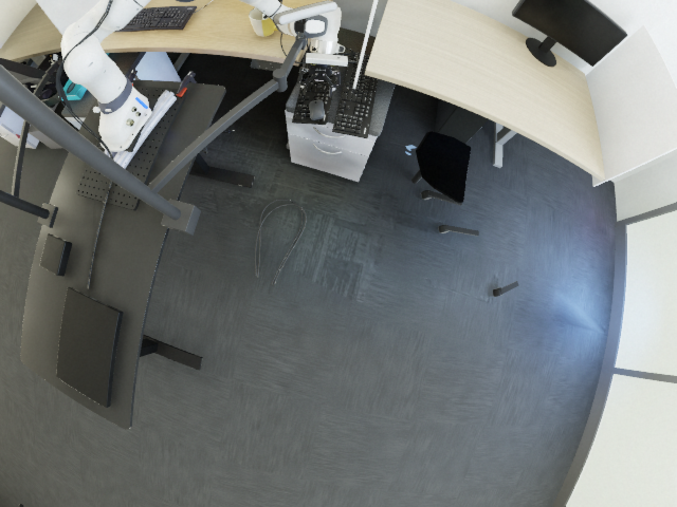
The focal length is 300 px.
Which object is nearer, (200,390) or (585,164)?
(585,164)

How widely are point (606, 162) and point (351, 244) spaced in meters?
1.380

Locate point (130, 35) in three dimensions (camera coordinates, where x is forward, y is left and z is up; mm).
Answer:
(878, 928, 976)

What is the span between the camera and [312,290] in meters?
1.529

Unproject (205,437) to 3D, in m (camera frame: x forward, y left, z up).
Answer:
(1.350, 0.732, -1.018)

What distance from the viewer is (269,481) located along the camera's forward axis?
4.402 feet

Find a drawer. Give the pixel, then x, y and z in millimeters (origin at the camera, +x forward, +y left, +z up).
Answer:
(350, 165), at (1448, -60, 434)

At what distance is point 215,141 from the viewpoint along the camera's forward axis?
5.257 feet

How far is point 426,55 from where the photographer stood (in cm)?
96.2

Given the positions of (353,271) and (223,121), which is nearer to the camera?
(223,121)

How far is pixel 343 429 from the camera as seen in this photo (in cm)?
143.1

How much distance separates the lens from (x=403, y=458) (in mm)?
1428

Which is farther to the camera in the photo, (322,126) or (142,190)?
(322,126)

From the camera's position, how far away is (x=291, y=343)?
4.852ft

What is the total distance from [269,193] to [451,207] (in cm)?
103.2

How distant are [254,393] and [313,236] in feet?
2.908

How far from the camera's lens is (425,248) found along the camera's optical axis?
161.7 cm

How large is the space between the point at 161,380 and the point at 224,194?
3.605 feet
